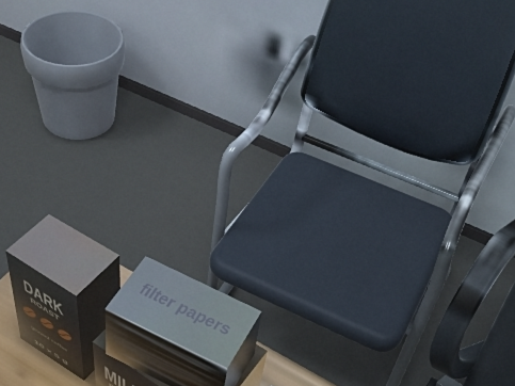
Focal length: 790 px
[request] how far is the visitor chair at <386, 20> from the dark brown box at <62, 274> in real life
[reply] 3.4 feet
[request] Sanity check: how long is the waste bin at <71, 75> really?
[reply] 1.2 feet
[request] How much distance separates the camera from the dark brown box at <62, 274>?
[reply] 2.6 feet
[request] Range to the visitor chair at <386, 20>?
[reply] 5.2 feet
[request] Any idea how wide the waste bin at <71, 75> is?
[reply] 0.8 feet
